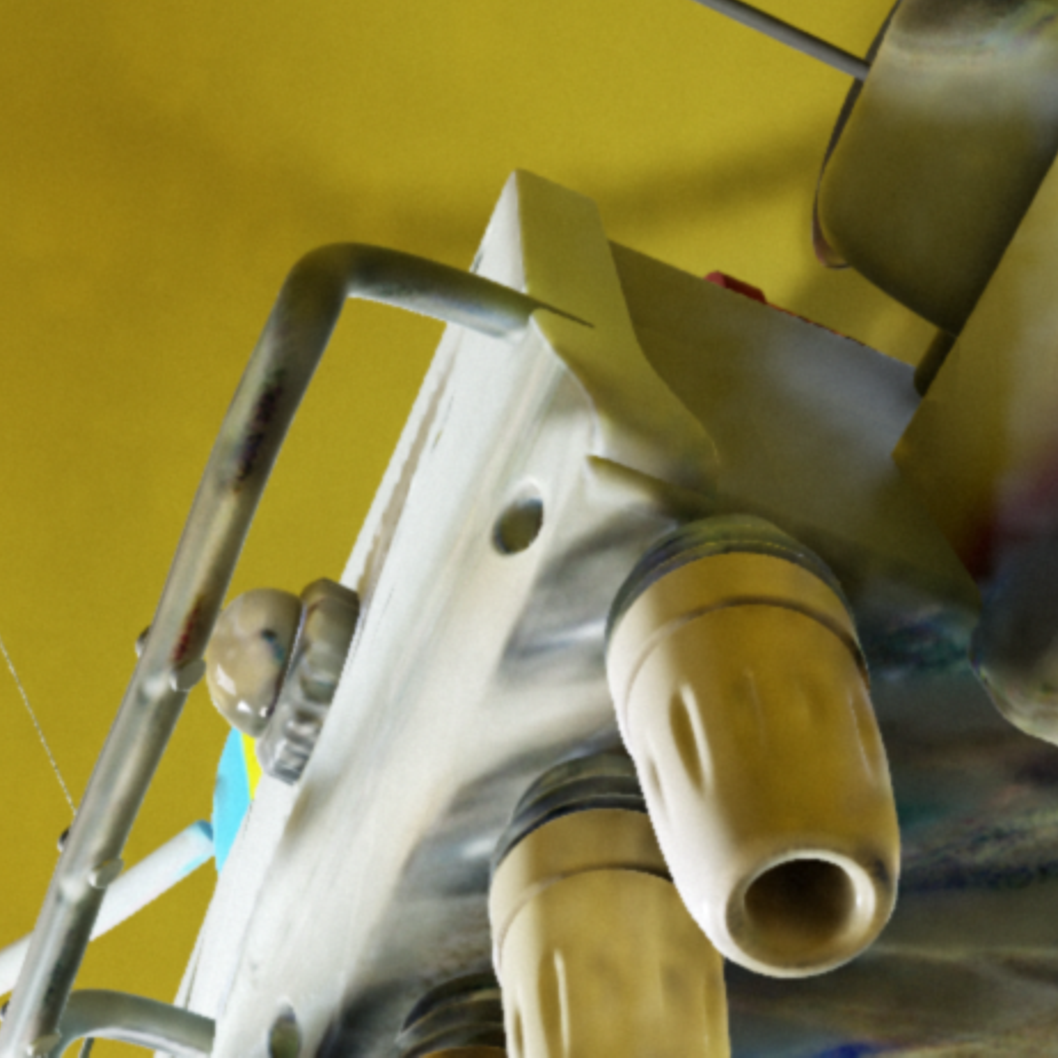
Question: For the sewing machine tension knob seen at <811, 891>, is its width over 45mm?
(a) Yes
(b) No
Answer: (b)

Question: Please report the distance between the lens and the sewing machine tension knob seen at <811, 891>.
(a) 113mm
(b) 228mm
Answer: (a)

